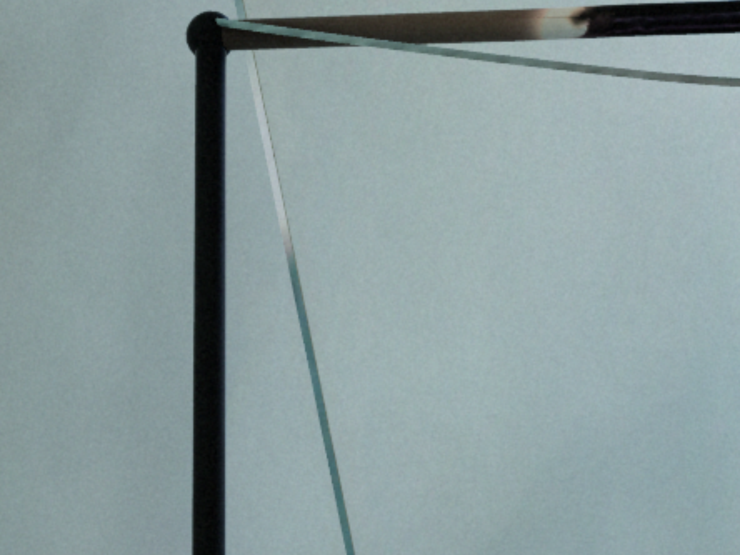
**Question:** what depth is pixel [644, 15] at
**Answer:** 2.33 m

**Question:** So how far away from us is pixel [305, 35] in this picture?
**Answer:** 2.39 m

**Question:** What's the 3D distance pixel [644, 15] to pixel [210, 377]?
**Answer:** 0.40 m

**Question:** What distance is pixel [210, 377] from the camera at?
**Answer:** 2.30 m

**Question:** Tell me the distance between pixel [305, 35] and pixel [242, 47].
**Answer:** 0.08 m

